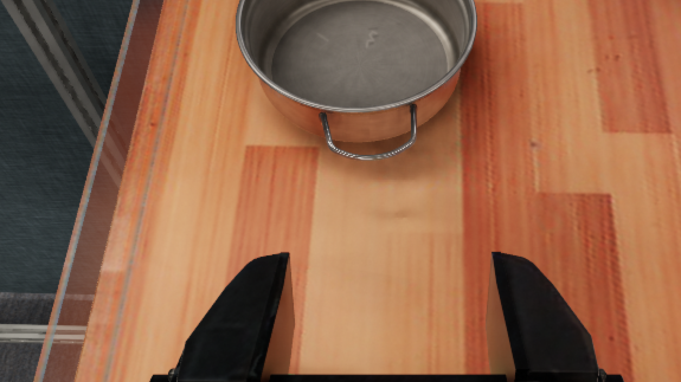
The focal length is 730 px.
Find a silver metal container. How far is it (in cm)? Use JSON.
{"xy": [419, 37], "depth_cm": 33.6}
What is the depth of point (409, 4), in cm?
34.4
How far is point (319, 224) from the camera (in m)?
0.29
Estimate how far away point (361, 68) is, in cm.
32.7
